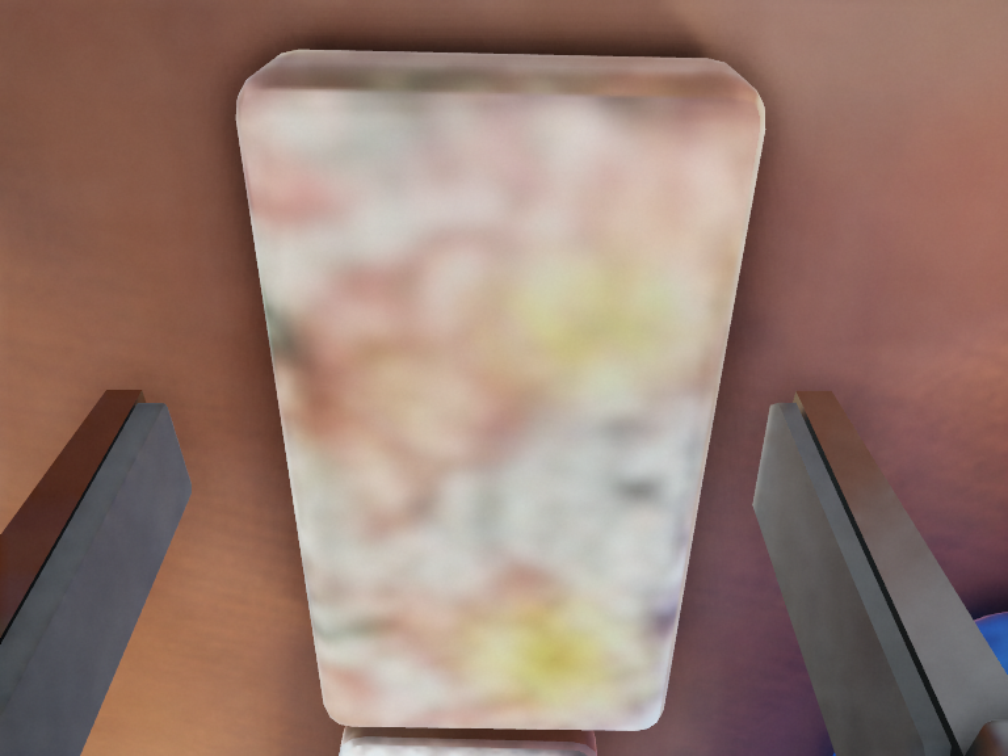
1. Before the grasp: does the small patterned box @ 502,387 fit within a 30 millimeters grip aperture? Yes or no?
No
